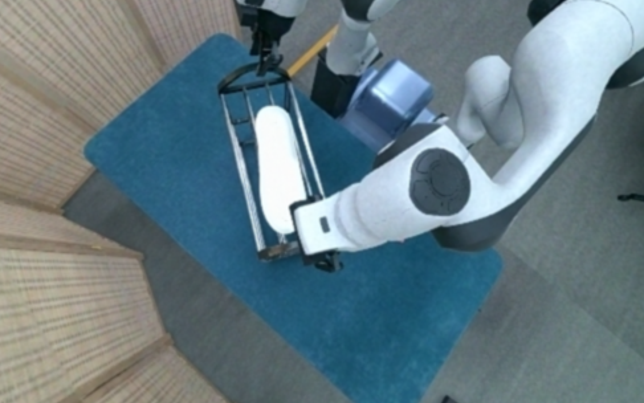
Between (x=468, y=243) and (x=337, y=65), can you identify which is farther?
(x=337, y=65)

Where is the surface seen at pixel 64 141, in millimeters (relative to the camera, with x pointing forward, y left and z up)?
(1323, 1239, 286)

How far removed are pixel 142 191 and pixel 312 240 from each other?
0.832 meters

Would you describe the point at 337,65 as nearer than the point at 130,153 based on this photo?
No

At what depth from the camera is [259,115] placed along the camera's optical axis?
614 mm

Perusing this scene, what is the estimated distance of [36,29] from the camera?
98.0 cm

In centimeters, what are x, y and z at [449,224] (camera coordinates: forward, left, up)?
(37.8, -15.4, -2.9)

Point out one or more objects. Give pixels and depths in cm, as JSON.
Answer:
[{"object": "white slipper", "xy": [285, 187], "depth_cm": 64.3}]

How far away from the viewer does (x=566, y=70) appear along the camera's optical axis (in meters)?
0.377

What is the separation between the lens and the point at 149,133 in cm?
100.2

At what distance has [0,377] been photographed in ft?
1.976

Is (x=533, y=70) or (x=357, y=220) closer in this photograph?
(x=357, y=220)

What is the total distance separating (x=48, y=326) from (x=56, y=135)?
93.4 centimetres

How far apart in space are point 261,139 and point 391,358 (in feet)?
2.636

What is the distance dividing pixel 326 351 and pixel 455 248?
0.707 meters

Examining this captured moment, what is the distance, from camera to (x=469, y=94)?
2.779ft

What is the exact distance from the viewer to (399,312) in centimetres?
100.3

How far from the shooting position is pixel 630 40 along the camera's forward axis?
37.6 cm
